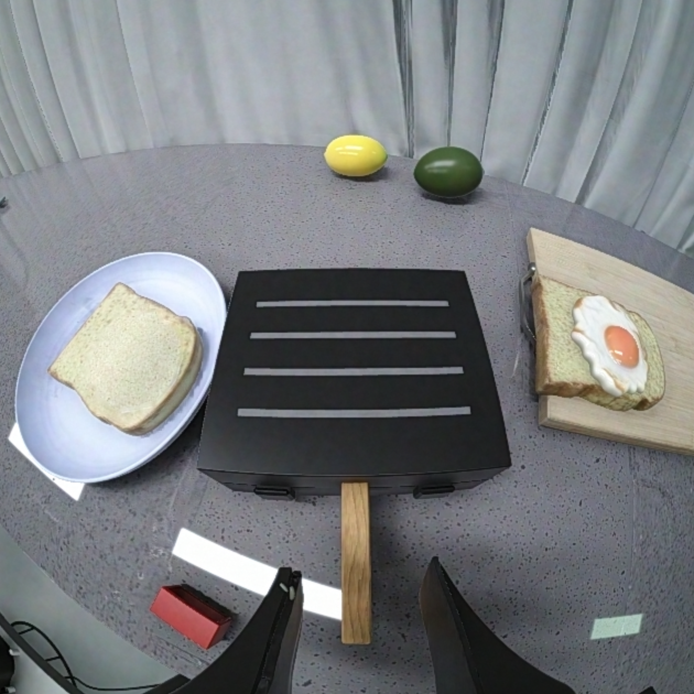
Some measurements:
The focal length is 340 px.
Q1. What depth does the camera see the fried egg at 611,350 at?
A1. about 208 millimeters

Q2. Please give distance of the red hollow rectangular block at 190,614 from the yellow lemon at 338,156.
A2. about 459 millimeters

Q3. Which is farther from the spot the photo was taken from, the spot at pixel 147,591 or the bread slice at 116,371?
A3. the bread slice at 116,371

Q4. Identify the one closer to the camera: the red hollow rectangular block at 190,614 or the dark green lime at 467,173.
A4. the red hollow rectangular block

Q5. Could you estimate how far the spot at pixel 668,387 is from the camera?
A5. about 218 millimeters

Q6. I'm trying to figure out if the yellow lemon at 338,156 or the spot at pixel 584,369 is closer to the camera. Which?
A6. the spot at pixel 584,369

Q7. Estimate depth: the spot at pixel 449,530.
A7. about 188 millimeters

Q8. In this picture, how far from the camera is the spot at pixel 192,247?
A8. about 337 millimeters

